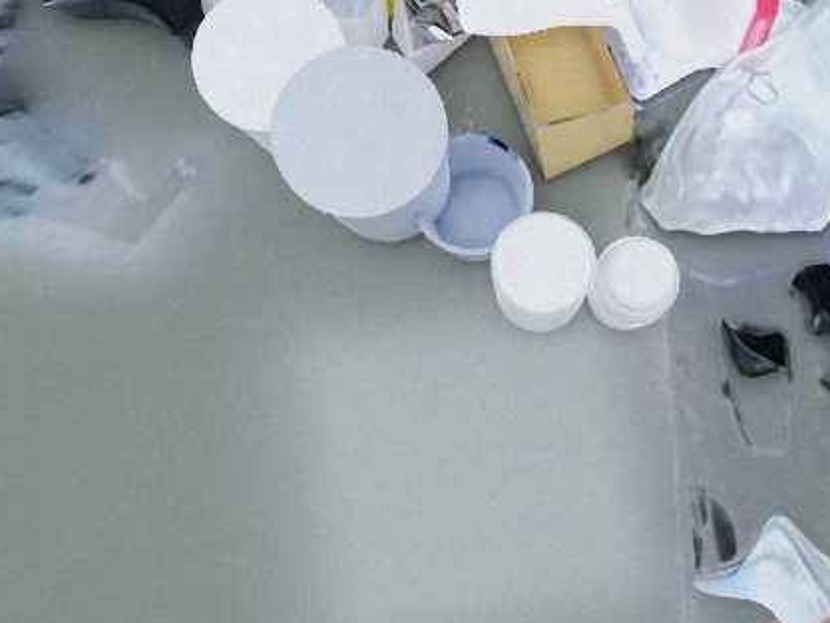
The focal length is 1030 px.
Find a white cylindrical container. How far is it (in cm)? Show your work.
Pixel: (528, 271)
Edge pixels: (493, 247), (587, 294)
Size in the image = √((587 - 493)² + (294 - 247)²) = 105 px
Real size ≈ 9.5 cm
Distance = focal length · real size / size in the image = 1030 · 9.5 / 105 = 93.2 cm
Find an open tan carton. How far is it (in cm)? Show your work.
Pixel: (596, 112)
Edge pixels: (517, 107), (618, 67)
Size in the image = √((618 - 517)² + (107 - 67)²) = 109 px
Real size ≈ 11.9 cm
Distance = focal length · real size / size in the image = 1030 · 11.9 / 109 = 112.4 cm
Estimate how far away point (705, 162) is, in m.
1.121
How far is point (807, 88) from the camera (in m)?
1.144
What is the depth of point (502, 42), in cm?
108.0
